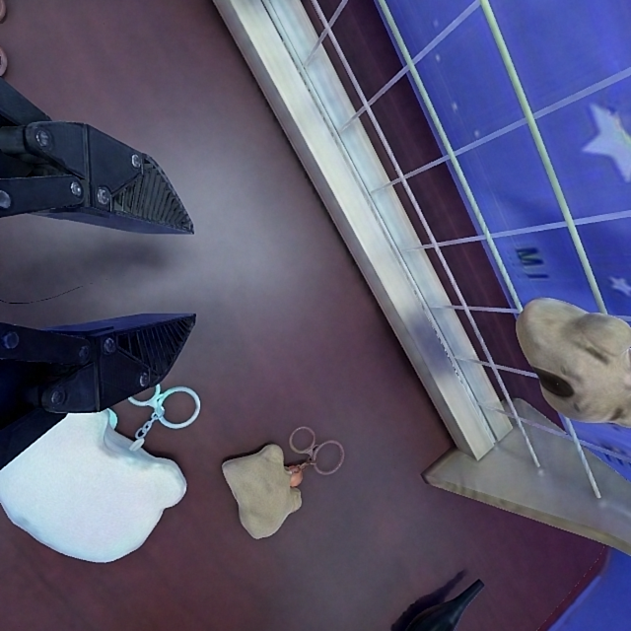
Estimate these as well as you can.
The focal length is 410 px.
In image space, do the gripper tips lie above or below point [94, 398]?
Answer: Above
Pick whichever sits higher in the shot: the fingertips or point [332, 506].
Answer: The fingertips
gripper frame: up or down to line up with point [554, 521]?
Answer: down
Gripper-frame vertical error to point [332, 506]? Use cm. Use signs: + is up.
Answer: -19.7
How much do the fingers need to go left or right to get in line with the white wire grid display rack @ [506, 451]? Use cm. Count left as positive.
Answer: -20.9
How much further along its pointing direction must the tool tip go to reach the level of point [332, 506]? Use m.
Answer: 0.148
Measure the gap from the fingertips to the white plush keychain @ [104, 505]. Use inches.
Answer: 6.3
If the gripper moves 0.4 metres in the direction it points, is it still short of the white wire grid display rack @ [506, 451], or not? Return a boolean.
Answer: False
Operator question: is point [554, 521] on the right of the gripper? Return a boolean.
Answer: True
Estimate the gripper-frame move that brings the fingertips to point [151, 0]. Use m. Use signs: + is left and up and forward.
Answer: +0.058, +0.186, +0.095
